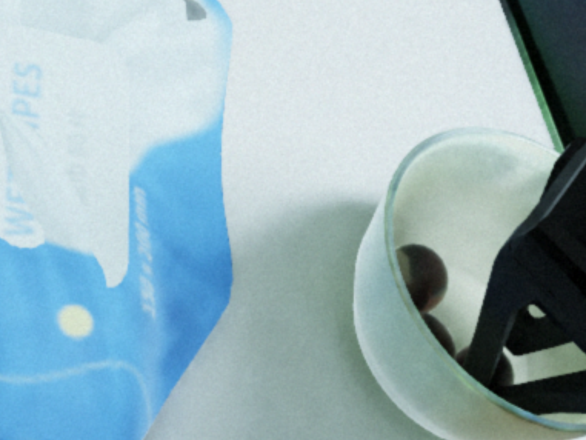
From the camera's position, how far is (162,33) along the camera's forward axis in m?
0.513

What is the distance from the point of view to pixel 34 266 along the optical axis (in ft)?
1.357

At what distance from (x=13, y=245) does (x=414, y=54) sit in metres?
0.228

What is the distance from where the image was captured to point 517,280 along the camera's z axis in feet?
1.304

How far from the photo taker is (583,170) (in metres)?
0.390

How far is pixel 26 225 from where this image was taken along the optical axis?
1.379ft

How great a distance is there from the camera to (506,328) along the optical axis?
0.422 m

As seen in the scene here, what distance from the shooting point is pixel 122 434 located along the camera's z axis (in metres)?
0.408

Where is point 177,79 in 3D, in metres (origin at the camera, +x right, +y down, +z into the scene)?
(-0.043, -0.053, 0.510)

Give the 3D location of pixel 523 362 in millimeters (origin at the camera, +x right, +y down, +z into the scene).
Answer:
(87, 54, 511)

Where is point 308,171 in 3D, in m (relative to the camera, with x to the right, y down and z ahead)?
(0.006, -0.018, 0.517)

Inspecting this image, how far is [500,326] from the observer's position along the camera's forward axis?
16.56 inches

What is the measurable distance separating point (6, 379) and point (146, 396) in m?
0.046

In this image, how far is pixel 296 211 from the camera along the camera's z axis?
1.653 ft

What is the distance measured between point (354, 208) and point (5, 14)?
0.147 metres
